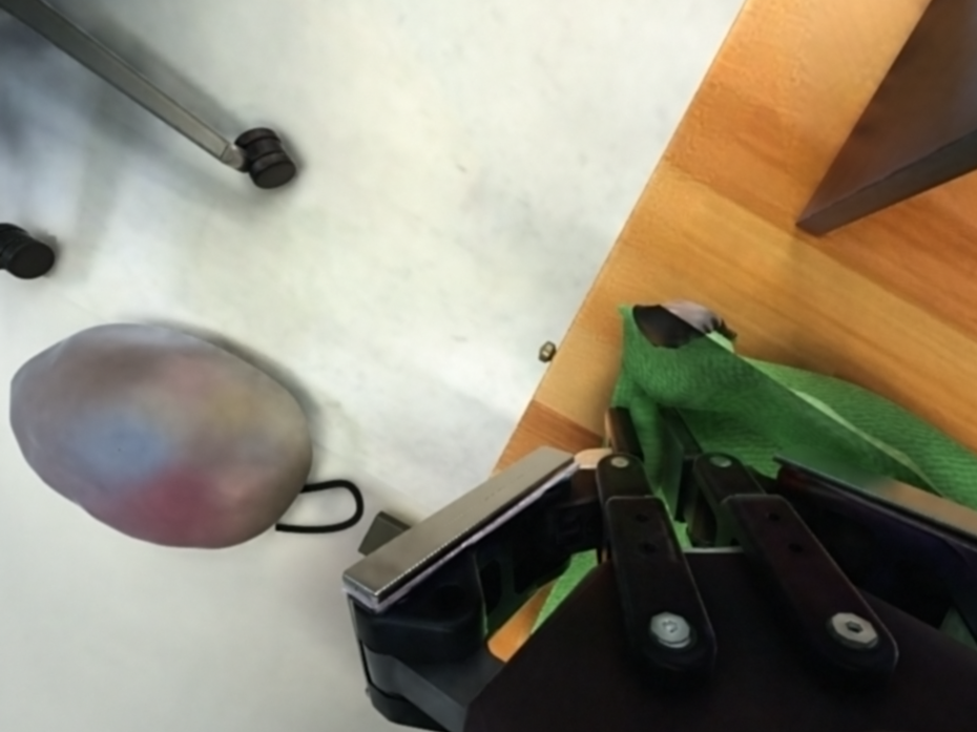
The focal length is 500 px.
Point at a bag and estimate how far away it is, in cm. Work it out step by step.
Position in the image: (203, 483)
Opposite edges: (137, 539), (235, 356)
Apparent size = √((235 − 137)² + (539 − 356)²) = 208 px
Actual size ≈ 28.1 cm
Depth = focal length × actual size / apparent size = 500 × 28.1 / 208 = 67.5 cm
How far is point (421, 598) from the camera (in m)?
0.083
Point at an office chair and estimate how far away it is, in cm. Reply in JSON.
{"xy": [266, 163], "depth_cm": 65.2}
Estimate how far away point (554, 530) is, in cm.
11.9
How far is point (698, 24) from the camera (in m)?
0.660
